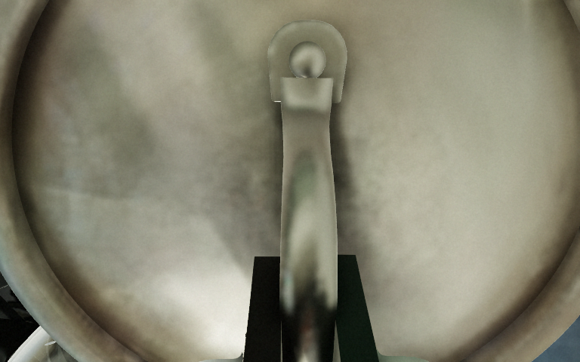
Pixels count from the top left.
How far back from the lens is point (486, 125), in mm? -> 116 millimeters
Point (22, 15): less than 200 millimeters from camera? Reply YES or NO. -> YES
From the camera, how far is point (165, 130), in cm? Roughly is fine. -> 12 centimeters
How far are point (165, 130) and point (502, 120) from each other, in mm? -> 89 millimeters
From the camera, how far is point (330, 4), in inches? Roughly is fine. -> 4 inches
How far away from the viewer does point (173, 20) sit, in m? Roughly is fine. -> 0.11 meters
